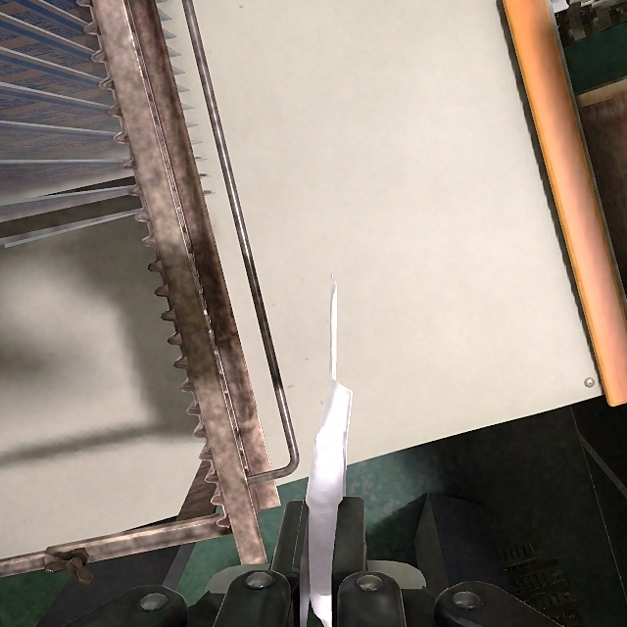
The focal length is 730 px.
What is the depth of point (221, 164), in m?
0.391
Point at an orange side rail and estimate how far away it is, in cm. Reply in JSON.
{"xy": [566, 142], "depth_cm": 59.3}
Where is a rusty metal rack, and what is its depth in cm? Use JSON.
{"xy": [197, 257], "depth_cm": 47.7}
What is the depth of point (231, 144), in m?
0.610
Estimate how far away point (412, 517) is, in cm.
154.1
